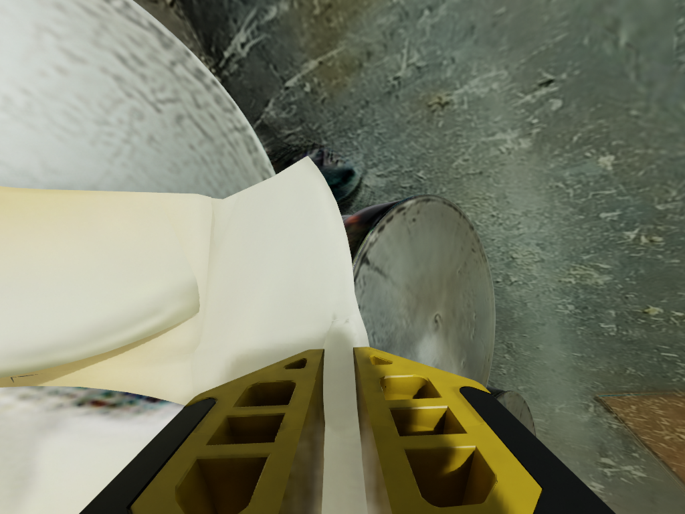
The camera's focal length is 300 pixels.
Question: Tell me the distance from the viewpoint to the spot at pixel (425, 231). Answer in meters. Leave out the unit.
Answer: 0.410

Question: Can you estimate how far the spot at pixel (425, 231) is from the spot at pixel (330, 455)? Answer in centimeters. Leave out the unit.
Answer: 34.6

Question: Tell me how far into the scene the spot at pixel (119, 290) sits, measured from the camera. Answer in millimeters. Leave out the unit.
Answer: 148

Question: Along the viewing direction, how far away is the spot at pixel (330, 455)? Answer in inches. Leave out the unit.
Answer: 4.0

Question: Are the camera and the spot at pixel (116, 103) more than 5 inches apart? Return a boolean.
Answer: True

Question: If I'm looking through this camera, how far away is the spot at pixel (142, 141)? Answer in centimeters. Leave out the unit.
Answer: 20.7

